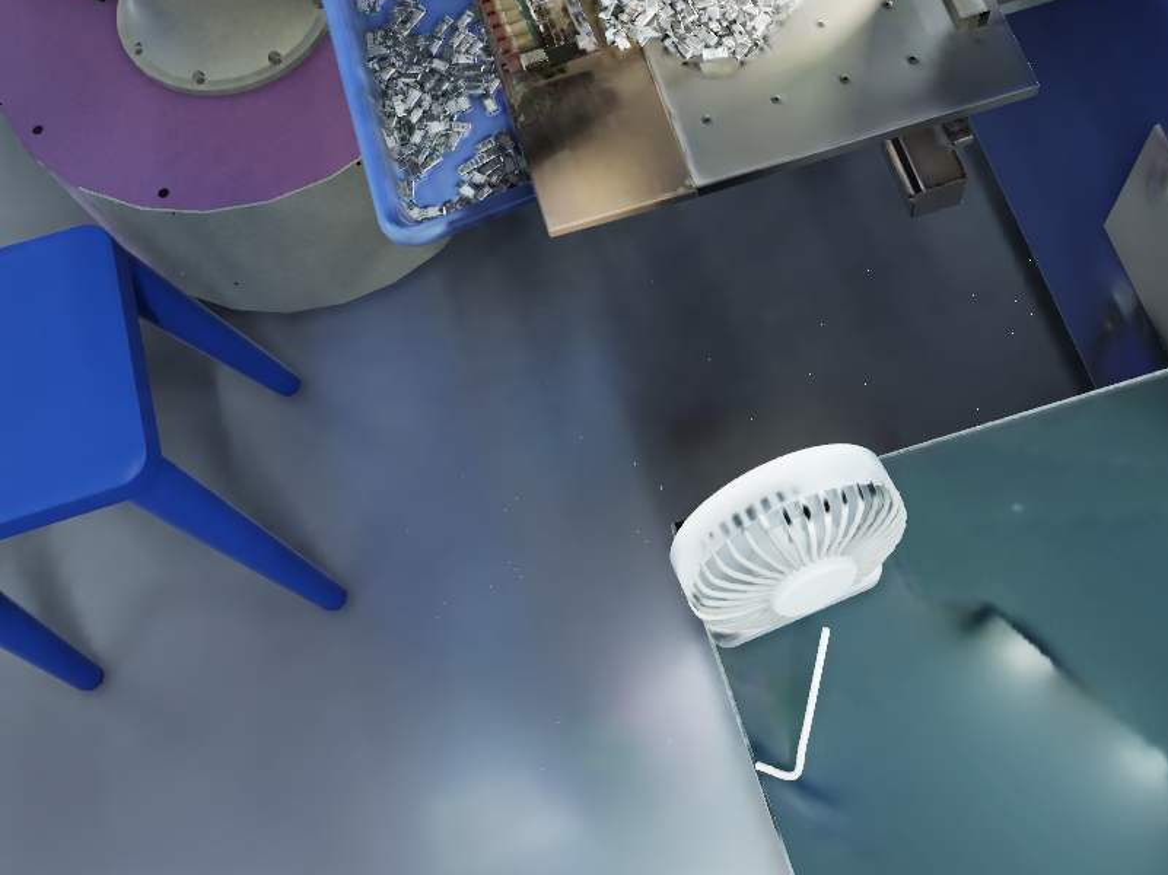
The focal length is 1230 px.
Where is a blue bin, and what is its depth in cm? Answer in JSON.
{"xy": [362, 88], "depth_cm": 91.3}
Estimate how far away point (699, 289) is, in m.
1.660
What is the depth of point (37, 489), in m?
1.082
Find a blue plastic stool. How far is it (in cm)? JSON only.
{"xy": [57, 409], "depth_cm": 110.9}
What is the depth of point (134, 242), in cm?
147.1
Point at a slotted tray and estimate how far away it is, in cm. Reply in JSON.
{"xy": [521, 19], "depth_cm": 85.0}
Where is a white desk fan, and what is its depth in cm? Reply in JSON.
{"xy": [833, 511], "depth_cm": 69.8}
